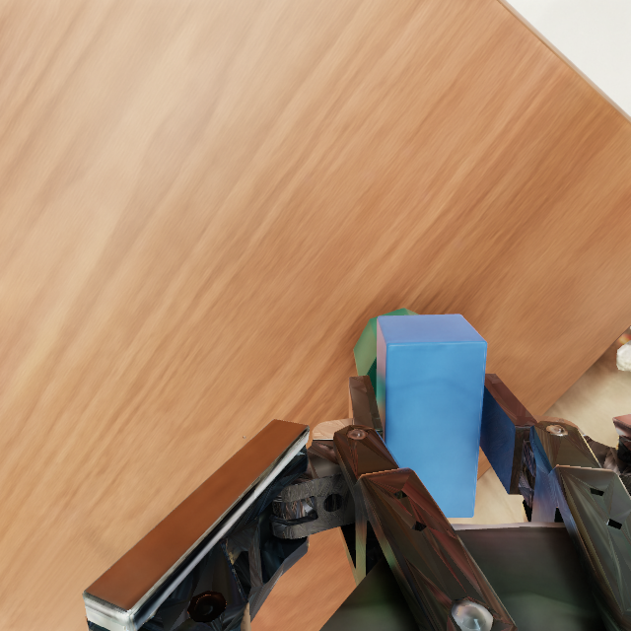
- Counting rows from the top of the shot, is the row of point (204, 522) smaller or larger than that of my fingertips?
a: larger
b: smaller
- a
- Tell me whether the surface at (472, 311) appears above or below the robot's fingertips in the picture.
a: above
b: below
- a
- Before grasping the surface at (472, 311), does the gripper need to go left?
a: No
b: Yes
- a
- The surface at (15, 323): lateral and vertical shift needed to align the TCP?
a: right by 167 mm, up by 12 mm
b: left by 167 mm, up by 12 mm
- b
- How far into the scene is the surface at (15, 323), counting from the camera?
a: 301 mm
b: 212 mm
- b
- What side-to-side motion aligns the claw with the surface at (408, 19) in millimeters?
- left by 2 mm
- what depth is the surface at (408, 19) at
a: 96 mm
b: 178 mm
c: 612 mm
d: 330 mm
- b
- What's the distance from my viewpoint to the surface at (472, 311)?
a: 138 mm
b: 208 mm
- b
